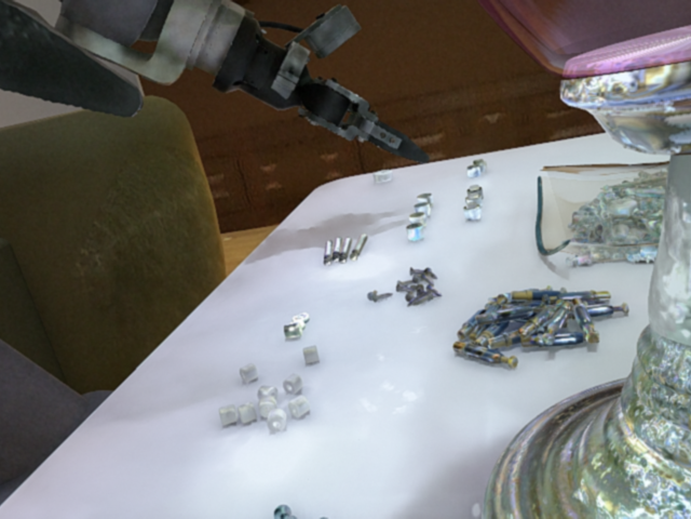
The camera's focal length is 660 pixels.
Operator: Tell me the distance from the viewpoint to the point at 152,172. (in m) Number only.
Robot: 1.41
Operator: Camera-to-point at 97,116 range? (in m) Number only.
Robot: 1.33
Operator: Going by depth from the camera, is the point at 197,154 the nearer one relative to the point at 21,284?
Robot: nope
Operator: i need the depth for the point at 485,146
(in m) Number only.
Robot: 2.38
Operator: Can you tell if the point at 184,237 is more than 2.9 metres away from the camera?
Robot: nope
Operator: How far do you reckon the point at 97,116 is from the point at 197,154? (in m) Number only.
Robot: 0.29
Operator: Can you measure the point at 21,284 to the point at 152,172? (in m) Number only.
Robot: 0.34
